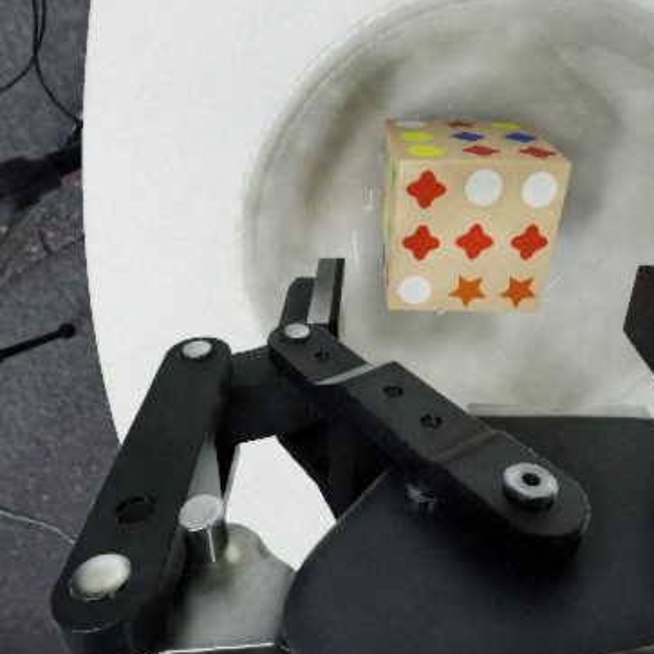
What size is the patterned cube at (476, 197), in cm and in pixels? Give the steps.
Actual size ≈ 7.0 cm
Edge pixels: (474, 310), (478, 121)
Size in the image = sqrt((478 - 474)^2 + (310 - 121)^2) = 189 px
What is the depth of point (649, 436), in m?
0.09
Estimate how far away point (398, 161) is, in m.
0.18
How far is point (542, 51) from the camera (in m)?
0.19
